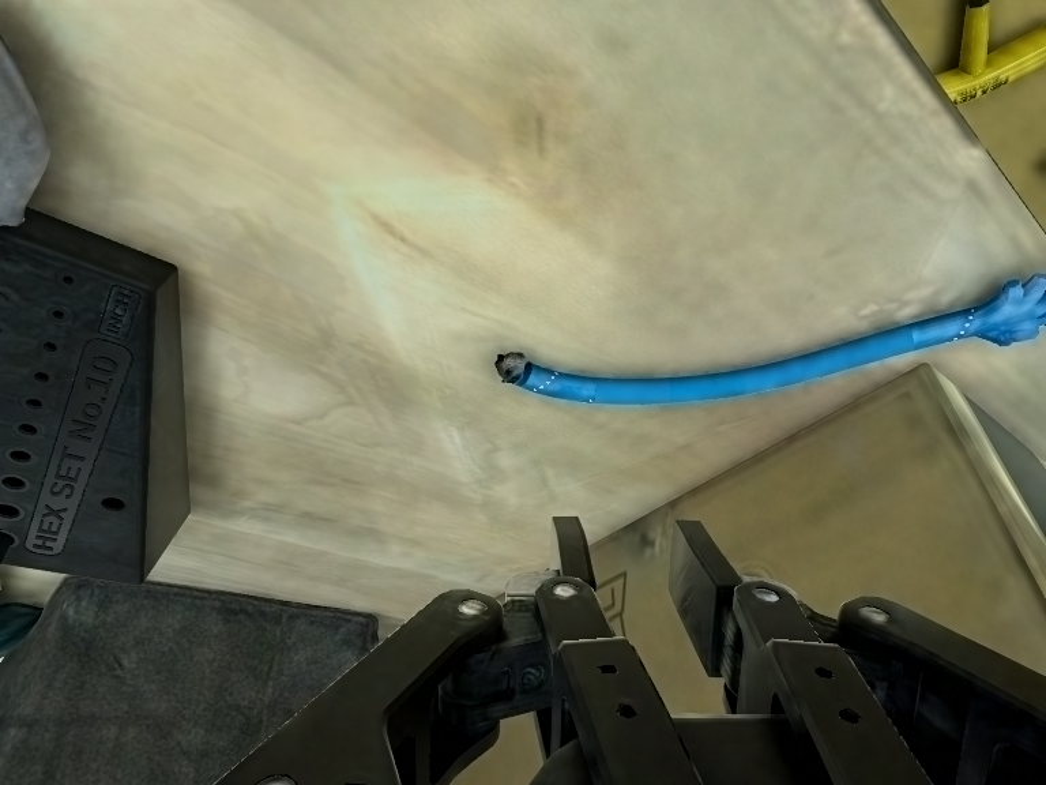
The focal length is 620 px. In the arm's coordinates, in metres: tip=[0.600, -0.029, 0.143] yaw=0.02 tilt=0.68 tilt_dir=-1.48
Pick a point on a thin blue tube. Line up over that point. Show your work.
Thin blue tube: at (1020, 319)
Spot straight below the gripper: (574, 263)
Offset right in the image ~ 0.189 m
Offset up in the image ~ -0.021 m
Image right, in the arm's axes = (cos(yaw), sin(yaw)) = (cos(0.02), sin(0.02)) = (1.000, 0.020)
Image up, in the arm's axes = (-sin(yaw), cos(yaw)) = (-0.020, 1.000)
Move = offset right * image right + offset up * image up = 0.189 * (1.000, 0.020) + (-0.021) * (-0.020, 1.000) = (0.189, -0.017) m
New position = tip + move = (0.600, -0.029) + (0.189, -0.017) = (0.789, -0.046) m
Length of the move = sqrt(0.189**2 + (-0.017)**2) = 0.190 m
Lined up to begin with (within 0.02 m)? 0.190 >= 0.02, so no
